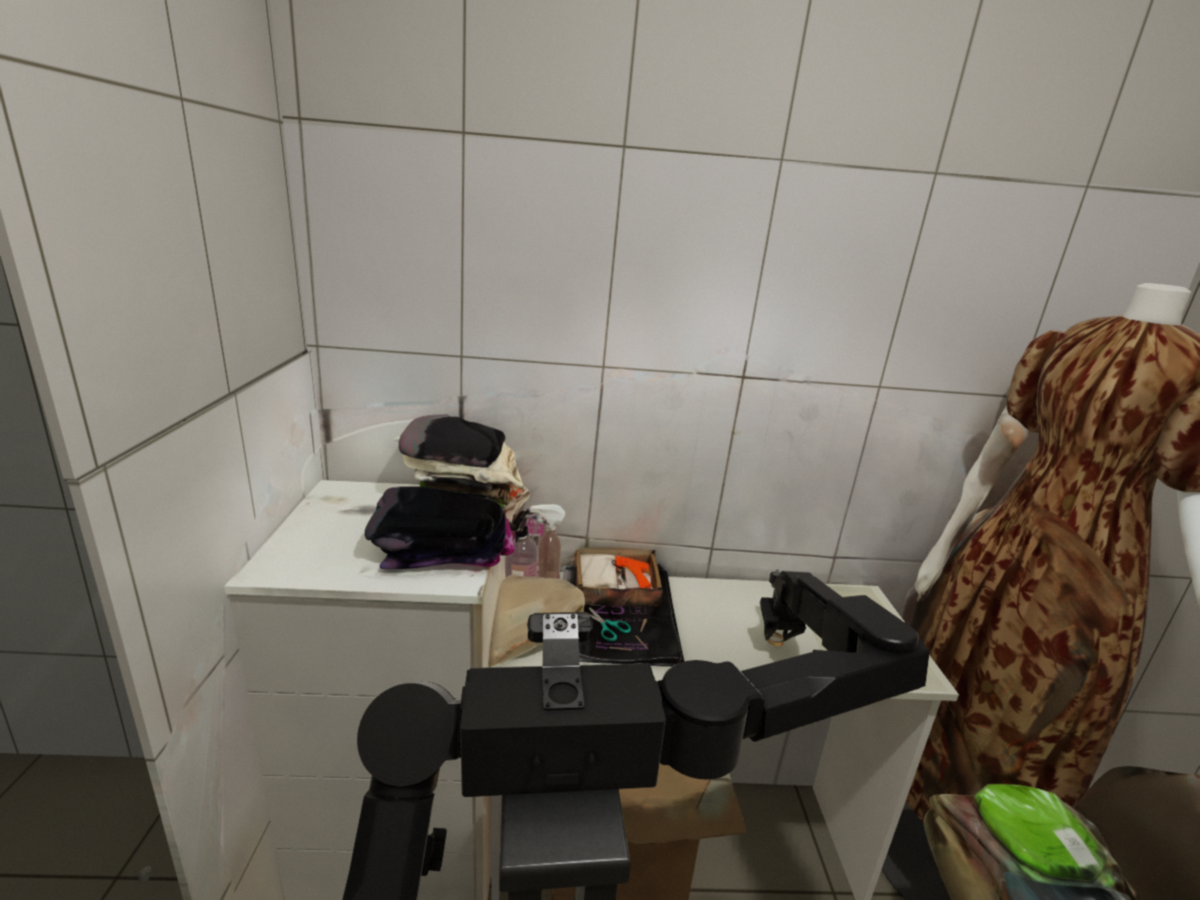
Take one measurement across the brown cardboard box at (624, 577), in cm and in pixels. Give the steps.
Actual size: about 20.9 cm
Opposite edges: (576, 577), (659, 577)
Size in pixels = 659 - 576 = 83 px
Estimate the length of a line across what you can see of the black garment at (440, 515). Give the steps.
Actual size: about 23.3 cm
Opposite edges: (372, 515), (489, 515)
Size in pixels = 489 - 372 = 117 px
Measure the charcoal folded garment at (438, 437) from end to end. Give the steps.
Actual size: about 22.4 cm
Opposite edges: (402, 432), (502, 446)
Size in pixels = sqrt((502 - 402)^2 + (446 - 432)^2) = 101 px
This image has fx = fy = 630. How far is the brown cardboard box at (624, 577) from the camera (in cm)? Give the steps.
Distance from the camera = focal length * actual size / size in pixels = 630 * 20.9 / 83 = 158.6 cm
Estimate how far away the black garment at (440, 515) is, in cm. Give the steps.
Distance from the camera = focal length * actual size / size in pixels = 630 * 23.3 / 117 = 125.5 cm
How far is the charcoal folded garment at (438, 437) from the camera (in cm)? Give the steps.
Distance from the camera = focal length * actual size / size in pixels = 630 * 22.4 / 101 = 139.7 cm
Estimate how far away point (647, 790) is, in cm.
121.2
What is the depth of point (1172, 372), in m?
1.091
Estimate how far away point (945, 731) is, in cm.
146.6
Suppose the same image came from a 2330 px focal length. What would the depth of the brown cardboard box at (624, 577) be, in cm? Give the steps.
Distance from the camera = focal length * actual size / size in pixels = 2330 * 20.9 / 83 = 586.7 cm
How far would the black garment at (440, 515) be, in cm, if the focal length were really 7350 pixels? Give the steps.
Distance from the camera = focal length * actual size / size in pixels = 7350 * 23.3 / 117 = 1463.7 cm
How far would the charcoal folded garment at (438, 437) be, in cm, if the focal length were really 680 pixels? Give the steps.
Distance from the camera = focal length * actual size / size in pixels = 680 * 22.4 / 101 = 150.8 cm
